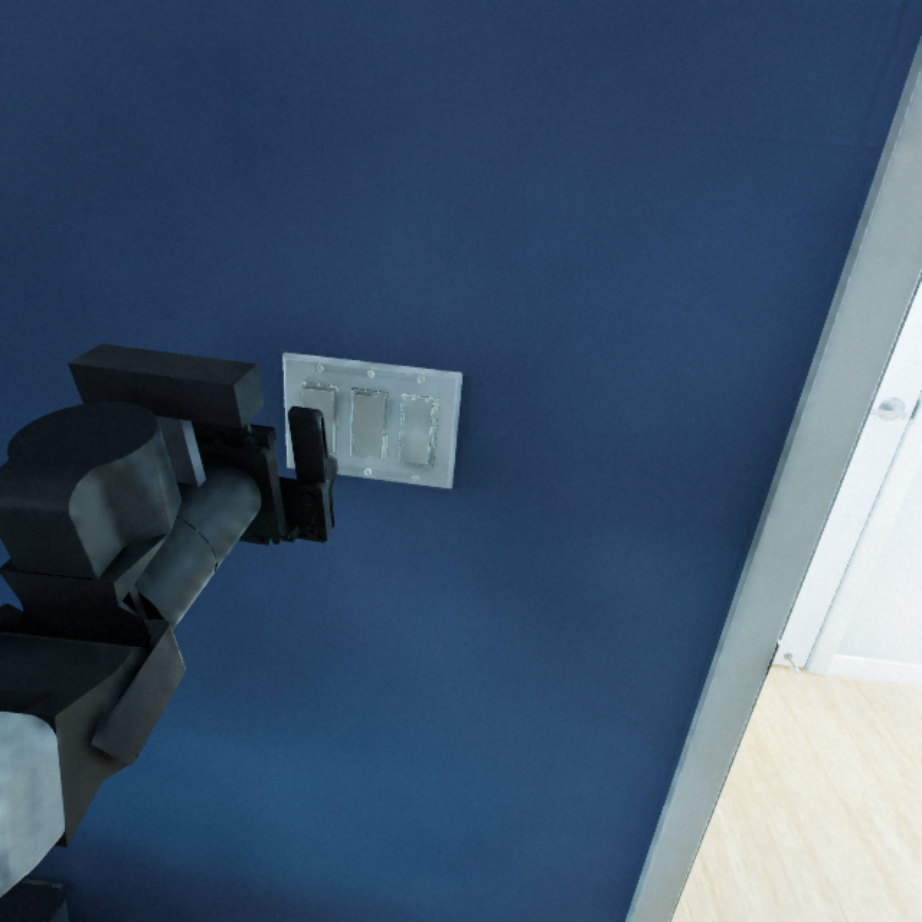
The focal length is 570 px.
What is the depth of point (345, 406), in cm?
51.7
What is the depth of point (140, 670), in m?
0.242
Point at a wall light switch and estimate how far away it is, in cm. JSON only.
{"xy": [441, 434], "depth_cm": 51.8}
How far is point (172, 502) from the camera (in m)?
0.272
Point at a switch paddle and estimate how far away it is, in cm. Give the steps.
Location: (415, 415)
Opposite edges: (414, 462), (419, 399)
Apparent size = √((419 - 414)² + (462 - 399)²) = 63 px
True size ≈ 6.0 cm
Depth = focal length · true size / apparent size = 570 · 6.0 / 63 = 54.3 cm
